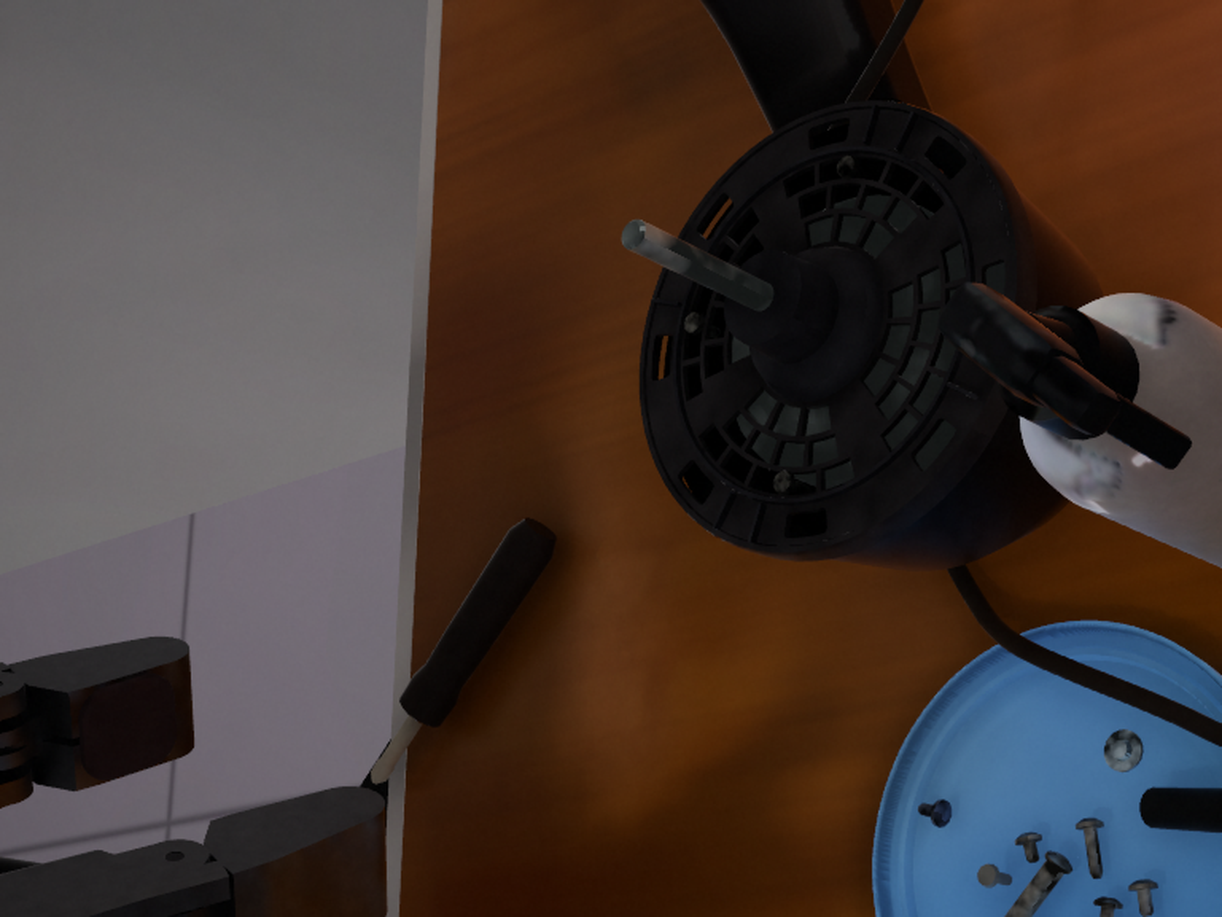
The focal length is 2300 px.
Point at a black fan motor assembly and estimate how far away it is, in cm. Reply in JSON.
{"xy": [826, 234], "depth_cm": 63.8}
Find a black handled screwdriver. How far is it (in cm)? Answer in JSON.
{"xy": [470, 647], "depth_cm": 79.5}
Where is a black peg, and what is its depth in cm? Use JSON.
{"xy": [1160, 814], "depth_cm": 59.8}
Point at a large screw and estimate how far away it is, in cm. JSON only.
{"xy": [1052, 860], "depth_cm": 62.1}
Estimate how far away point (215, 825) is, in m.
0.605
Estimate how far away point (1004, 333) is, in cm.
46.7
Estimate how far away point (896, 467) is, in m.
0.591
